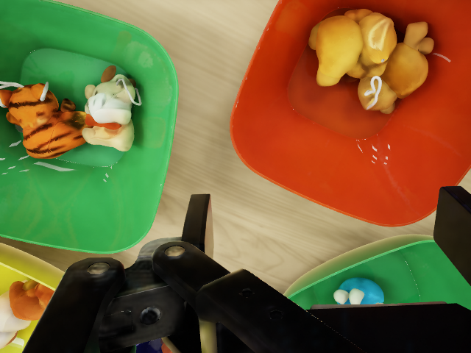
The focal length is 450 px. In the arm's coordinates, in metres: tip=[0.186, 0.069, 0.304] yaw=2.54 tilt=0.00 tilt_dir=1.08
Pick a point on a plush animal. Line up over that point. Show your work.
Plush animal: pixel (377, 96)
Where the gripper would land: (270, 86)
Error right in the image ≈ 0.088 m
Error up in the image ≈ -0.008 m
Image right, in the arm's axes = (cos(yaw), sin(yaw)) = (cos(2.54), sin(2.54)) = (-0.824, 0.566)
Image up, in the arm's axes = (-sin(yaw), cos(yaw)) = (-0.566, -0.824)
Move = error right * image right + error up * image up = 0.088 * (-0.824, 0.566) + (-0.008) * (-0.566, -0.824) = (-0.068, 0.056) m
New position = tip + move = (0.186, 0.069) + (-0.068, 0.056) = (0.118, 0.125) m
Distance to move = sqrt((-0.068)^2 + 0.056^2) = 0.088 m
Lined up to begin with (within 0.02 m)? 0.088 >= 0.02, so no
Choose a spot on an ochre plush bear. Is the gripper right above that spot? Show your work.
Ochre plush bear: pixel (356, 45)
Where the gripper would land: (270, 86)
Error right in the image ≈ 0.069 m
Error up in the image ≈ 0.034 m
Image right, in the arm's axes = (cos(yaw), sin(yaw)) = (cos(2.54), sin(2.54)) = (-0.824, 0.566)
Image up, in the arm's axes = (-sin(yaw), cos(yaw)) = (-0.566, -0.824)
Move = error right * image right + error up * image up = 0.069 * (-0.824, 0.566) + 0.034 * (-0.566, -0.824) = (-0.076, 0.011) m
New position = tip + move = (0.186, 0.069) + (-0.076, 0.011) = (0.110, 0.080) m
Distance to move = sqrt((-0.076)^2 + 0.011^2) = 0.077 m
Lined up (within 0.02 m)? 0.077 >= 0.02, so no
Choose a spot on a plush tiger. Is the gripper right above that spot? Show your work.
Plush tiger: pixel (61, 131)
Where the gripper would land: (270, 86)
Error right in the image ≈ -0.185 m
Error up in the image ≈ -0.031 m
Image right, in the arm's axes = (cos(yaw), sin(yaw)) = (cos(2.54), sin(2.54)) = (-0.824, 0.566)
Image up, in the arm's axes = (-sin(yaw), cos(yaw)) = (-0.566, -0.824)
Move = error right * image right + error up * image up = -0.185 * (-0.824, 0.566) + (-0.031) * (-0.566, -0.824) = (0.170, -0.079) m
New position = tip + move = (0.186, 0.069) + (0.170, -0.079) = (0.356, -0.010) m
Distance to move = sqrt(0.170^2 + (-0.079)^2) = 0.187 m
Lined up (within 0.02 m)? 0.187 >= 0.02, so no
